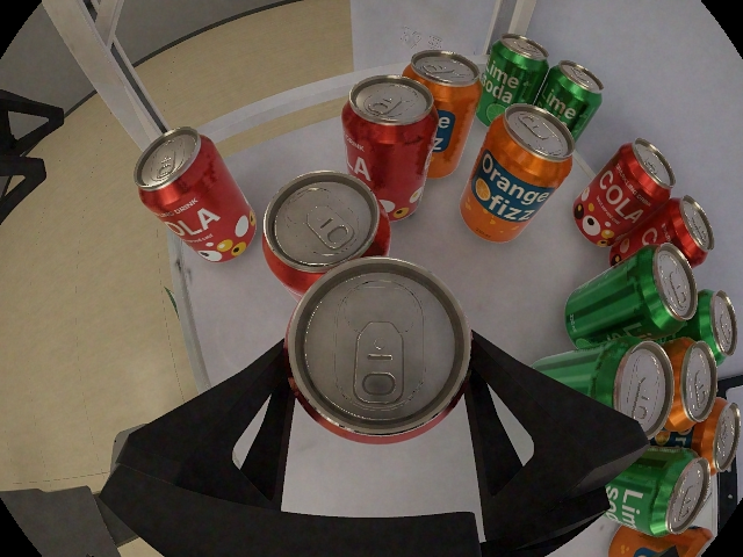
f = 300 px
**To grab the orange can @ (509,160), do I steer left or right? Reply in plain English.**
The lateral correction needed for the orange can @ (509,160) is to the right.

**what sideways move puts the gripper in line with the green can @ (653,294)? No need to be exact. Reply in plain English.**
Relative to the jaws, the side-to-side position of the green can @ (653,294) is 17 cm to the right.

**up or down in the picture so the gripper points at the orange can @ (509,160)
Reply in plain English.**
From the wrist cam's viewpoint, getting the tool on the orange can @ (509,160) means going up.

